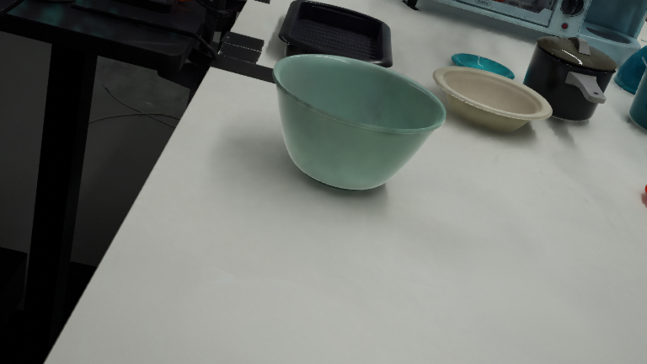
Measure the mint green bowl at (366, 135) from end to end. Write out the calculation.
True size: about 13.5 cm
Endpoints: (278, 106), (424, 143)
Size in the image = sqrt((424 - 278)^2 + (143 - 106)^2) = 151 px
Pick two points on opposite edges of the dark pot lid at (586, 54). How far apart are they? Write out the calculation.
True size: about 11.1 cm
Endpoints: (538, 38), (616, 64)
Size in the image = sqrt((616 - 538)^2 + (64 - 38)^2) = 82 px
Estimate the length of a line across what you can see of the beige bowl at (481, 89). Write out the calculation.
True size: about 14.0 cm
Endpoints: (434, 82), (544, 118)
Size in the image = sqrt((544 - 434)^2 + (118 - 82)^2) = 116 px
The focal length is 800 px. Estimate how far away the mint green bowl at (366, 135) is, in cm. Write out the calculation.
Depth = focal length * true size / size in the image = 800 * 13.5 / 151 = 71.5 cm
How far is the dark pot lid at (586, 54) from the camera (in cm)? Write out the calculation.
Depth = focal length * true size / size in the image = 800 * 11.1 / 82 = 108.3 cm
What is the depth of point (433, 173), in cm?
84.4
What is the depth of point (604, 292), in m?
0.707
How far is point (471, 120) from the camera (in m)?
1.002
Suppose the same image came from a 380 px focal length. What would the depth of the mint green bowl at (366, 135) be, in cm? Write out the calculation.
Depth = focal length * true size / size in the image = 380 * 13.5 / 151 = 34.0 cm
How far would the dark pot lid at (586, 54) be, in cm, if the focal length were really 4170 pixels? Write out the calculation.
Depth = focal length * true size / size in the image = 4170 * 11.1 / 82 = 564.5 cm
